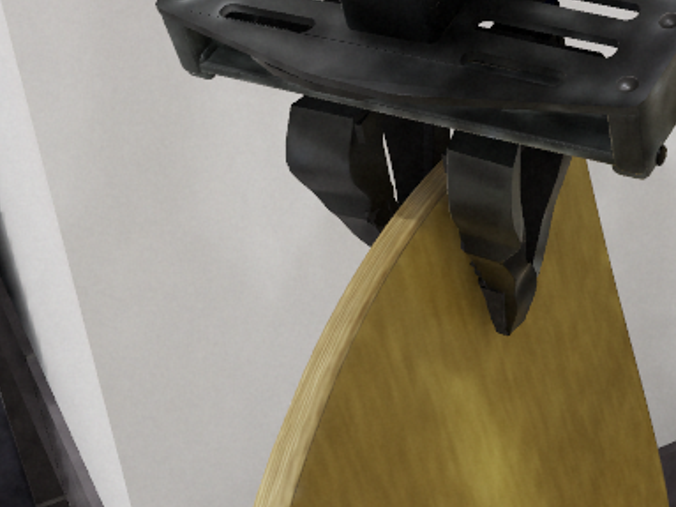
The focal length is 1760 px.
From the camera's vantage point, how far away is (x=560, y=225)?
574 millimetres

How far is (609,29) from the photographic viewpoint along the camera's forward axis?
16.96 inches

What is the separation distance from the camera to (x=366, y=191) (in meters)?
0.488

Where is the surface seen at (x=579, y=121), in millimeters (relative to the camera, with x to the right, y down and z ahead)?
(60, -33, 436)

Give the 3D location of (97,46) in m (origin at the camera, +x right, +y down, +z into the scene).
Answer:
(-0.113, -0.098, 0.853)

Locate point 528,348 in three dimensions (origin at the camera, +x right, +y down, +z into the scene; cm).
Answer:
(6.1, 3.0, 55.6)

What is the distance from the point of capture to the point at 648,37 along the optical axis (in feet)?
1.395

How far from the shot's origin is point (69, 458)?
1.295 m

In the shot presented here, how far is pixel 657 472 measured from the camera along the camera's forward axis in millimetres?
664

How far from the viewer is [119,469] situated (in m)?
1.053

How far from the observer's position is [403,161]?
1.697 feet

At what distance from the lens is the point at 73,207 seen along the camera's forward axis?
35.68 inches
